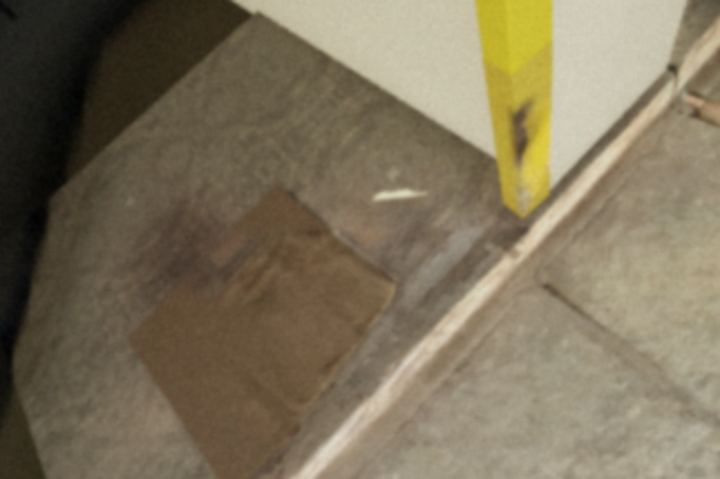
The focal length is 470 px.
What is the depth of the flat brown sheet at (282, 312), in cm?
122.6
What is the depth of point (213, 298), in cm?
132.0
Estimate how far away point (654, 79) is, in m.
1.103
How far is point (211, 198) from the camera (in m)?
1.469
